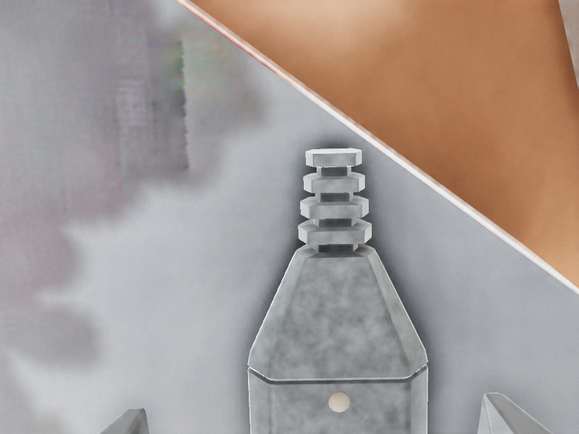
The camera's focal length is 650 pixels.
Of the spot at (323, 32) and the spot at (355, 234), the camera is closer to the spot at (355, 234).
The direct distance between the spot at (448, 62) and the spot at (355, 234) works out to 0.78 meters.
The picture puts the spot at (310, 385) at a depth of 0.12 meters.
